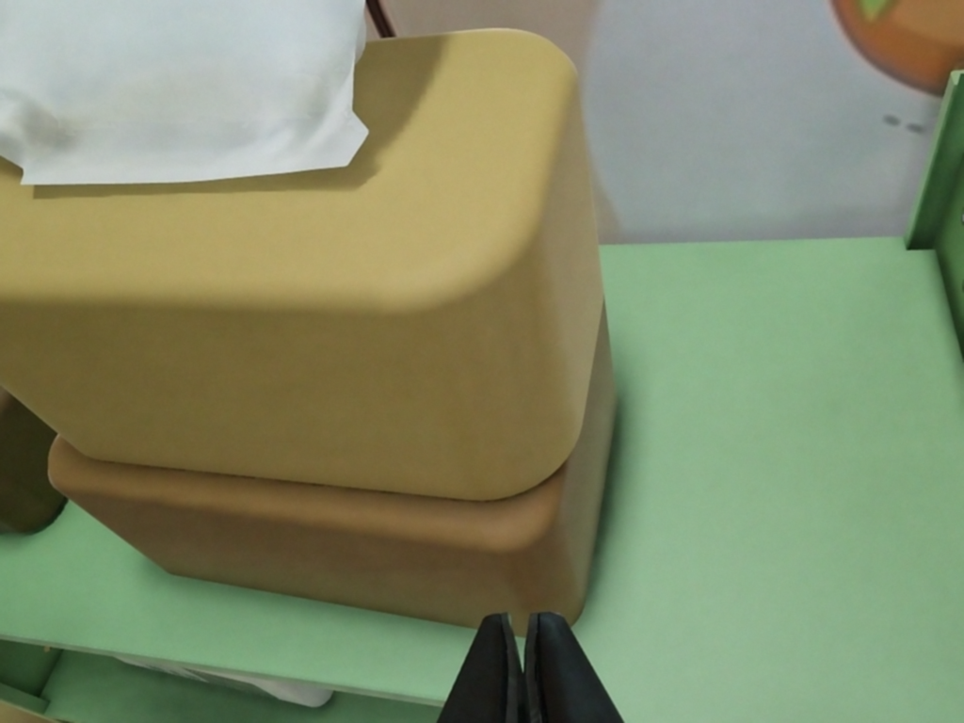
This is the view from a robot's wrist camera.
**How should I move, left or right, to get my gripper in line with the spot at (445, 584)?**
left

**Describe the move, relative to the hand, that would put the fingertips at the spot at (473, 78). Answer in centimeters. No need to be exact. Use signs: + is right and up and forward.**
-1, 6, 11

**By how much should the gripper move forward to bring its tips level with the spot at (445, 584)? Answer in centimeters. No need to be exact.**
9

**For alignment with the spot at (55, 167), how should the TCP move sideways and vertically in the tool frame? Answer in centimeters. No need to be exact. Count right and up as positive.**
-11, 4

**How far forward of the tool tip is the spot at (55, 167), along the tool axis? Answer in centimeters. No need to be exact.**
11

